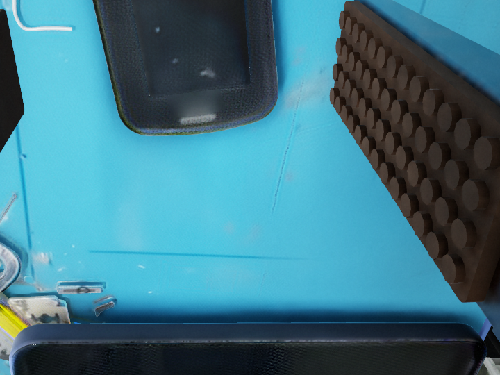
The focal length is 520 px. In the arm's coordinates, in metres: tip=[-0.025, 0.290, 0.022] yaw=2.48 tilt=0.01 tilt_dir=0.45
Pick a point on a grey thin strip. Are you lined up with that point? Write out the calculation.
Grey thin strip: pixel (89, 289)
Where the gripper would land: (175, 8)
Gap right in the image ≈ -0.034 m
Gap up in the image ≈ -0.104 m
Image right, in the arm's axes = (cos(yaw), sin(yaw)) = (cos(2.48), sin(2.48)) = (-0.789, 0.614)
Image up, in the arm's axes = (-sin(yaw), cos(yaw)) = (-0.614, -0.789)
Move = gap right × image right + gap up × image up = -0.034 × (-0.789, 0.614) + (-0.104) × (-0.614, -0.789) = (0.091, 0.061) m
New position = tip + move = (-0.025, 0.290) + (0.091, 0.061) = (0.066, 0.351) m
Distance to move = √(0.091² + 0.061²) = 0.110 m
Lined up (within 0.02 m)? 0.110 ≥ 0.02, so no
